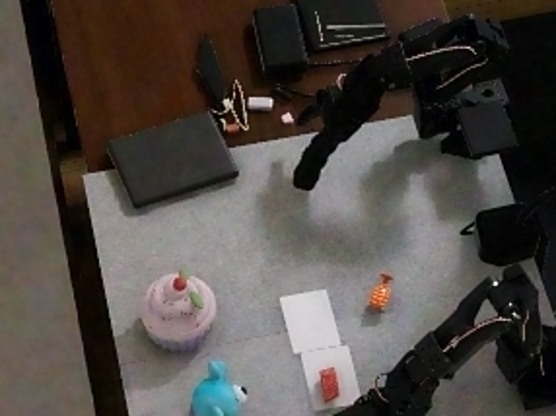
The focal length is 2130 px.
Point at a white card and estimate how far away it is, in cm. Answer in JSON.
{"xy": [312, 362], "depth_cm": 270.6}
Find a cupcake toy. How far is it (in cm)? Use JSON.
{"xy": [187, 313], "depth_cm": 265.4}
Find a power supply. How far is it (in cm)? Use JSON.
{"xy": [282, 20], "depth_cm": 298.7}
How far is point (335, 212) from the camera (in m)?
2.841
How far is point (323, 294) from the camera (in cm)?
276.6
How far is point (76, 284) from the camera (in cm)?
351.4
